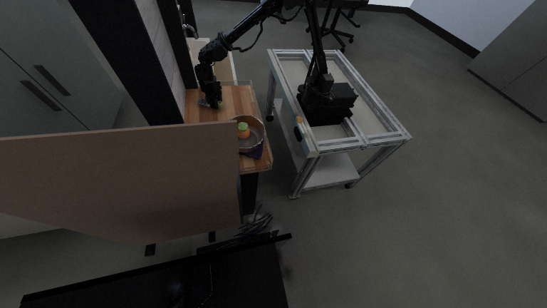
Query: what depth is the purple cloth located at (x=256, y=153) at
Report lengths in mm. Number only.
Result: 524
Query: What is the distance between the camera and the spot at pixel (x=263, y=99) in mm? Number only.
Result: 1482
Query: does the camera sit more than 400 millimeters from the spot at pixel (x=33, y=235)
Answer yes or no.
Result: yes
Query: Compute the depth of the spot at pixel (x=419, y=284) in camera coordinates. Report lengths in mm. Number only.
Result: 859
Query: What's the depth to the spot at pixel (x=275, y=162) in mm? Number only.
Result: 1149
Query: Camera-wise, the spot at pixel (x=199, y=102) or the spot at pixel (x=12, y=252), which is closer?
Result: spot at pixel (x=199, y=102)
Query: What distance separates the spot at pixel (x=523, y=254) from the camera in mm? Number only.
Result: 1005
